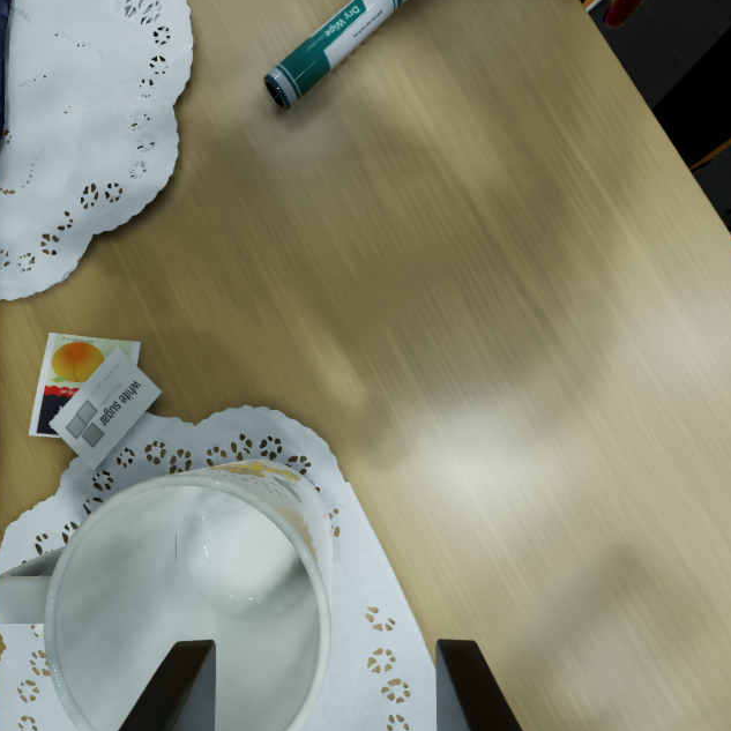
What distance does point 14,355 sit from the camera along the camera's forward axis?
231 mm

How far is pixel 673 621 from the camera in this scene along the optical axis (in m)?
0.21

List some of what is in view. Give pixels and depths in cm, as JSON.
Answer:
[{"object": "tea packet", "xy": [62, 374], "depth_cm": 22.6}, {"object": "sugar packet", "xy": [94, 414], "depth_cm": 22.1}, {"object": "marker", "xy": [289, 84], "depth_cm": 21.5}]

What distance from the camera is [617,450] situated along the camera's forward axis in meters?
0.22

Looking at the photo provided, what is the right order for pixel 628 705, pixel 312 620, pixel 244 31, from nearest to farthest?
1. pixel 312 620
2. pixel 628 705
3. pixel 244 31

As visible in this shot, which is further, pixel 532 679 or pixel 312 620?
pixel 532 679

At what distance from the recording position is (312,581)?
0.432 ft

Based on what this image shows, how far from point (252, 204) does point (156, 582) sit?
194 mm

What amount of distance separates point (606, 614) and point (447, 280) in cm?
18.2

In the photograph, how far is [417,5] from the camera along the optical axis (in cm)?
23.3

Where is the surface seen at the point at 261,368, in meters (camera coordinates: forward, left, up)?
(0.226, 0.057, -0.002)

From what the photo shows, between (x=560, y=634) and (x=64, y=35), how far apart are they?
0.43m

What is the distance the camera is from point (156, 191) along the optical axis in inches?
8.89

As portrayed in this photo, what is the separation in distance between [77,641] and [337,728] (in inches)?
5.59

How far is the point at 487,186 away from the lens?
0.23 meters

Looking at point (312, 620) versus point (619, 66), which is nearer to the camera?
point (312, 620)

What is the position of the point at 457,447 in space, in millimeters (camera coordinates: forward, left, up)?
(221, -47, -42)

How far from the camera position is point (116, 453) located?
22.3 cm
